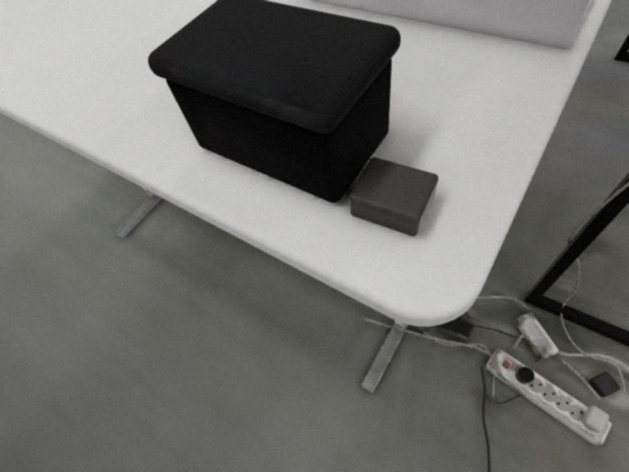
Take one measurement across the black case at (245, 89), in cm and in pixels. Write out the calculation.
True span ≈ 20.5 cm
Edges: (152, 71), (388, 119)
Span in the image = √((388 − 152)² + (119 − 71)²) = 241 px
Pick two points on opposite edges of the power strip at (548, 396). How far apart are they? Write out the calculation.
True span ≈ 6.4 cm
Edges: (540, 408), (556, 386)
Span in the image = √((556 − 540)² + (408 − 386)²) = 27 px
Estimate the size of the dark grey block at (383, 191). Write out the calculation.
True span ≈ 6.1 cm
Edges: (357, 182), (429, 207)
Span in the image = √((429 − 357)² + (207 − 182)²) = 76 px
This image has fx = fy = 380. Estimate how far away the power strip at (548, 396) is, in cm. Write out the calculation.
Distance from the camera = focal length × true span / span in the image = 380 × 6.4 / 27 = 90.1 cm
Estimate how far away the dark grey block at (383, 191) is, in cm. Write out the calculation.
Distance from the camera = focal length × true span / span in the image = 380 × 6.1 / 76 = 30.5 cm
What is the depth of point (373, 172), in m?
0.316
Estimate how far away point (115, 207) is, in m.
1.395
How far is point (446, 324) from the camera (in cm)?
98.4
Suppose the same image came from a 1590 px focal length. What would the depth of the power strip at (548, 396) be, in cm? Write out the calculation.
Distance from the camera = focal length × true span / span in the image = 1590 × 6.4 / 27 = 376.9 cm
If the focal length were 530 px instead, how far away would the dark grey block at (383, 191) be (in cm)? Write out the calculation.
Distance from the camera = focal length × true span / span in the image = 530 × 6.1 / 76 = 42.5 cm
